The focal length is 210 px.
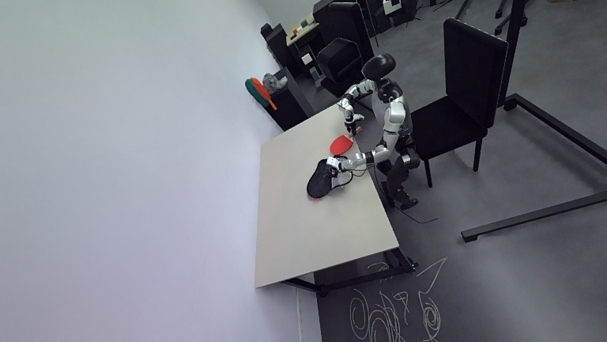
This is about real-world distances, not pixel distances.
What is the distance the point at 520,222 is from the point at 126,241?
1962 millimetres

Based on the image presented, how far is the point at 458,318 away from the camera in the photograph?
3.998ft

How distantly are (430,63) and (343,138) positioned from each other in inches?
76.89

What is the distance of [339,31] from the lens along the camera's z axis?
2.237 meters

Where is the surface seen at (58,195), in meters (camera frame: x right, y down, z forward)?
(-0.741, 0.075, 0.625)

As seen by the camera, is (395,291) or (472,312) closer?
(472,312)

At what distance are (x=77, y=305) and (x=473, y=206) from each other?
6.759ft

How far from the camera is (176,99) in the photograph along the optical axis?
1223 mm

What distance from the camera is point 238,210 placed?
4.257 feet

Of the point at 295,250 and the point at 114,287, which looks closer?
the point at 114,287

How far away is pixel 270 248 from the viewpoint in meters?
1.229

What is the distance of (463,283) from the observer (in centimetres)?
129.1

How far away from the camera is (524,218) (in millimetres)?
1210

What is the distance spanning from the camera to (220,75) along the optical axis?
1812 mm

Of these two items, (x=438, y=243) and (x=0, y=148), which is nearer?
(x=0, y=148)

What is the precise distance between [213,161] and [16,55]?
0.785m

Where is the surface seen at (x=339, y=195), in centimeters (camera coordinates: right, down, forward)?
(20.7, 13.9, 118.6)

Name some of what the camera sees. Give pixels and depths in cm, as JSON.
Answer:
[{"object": "table tennis paddle", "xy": [337, 144], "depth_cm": 139.6}, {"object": "black seat", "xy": [479, 87], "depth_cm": 111.1}]
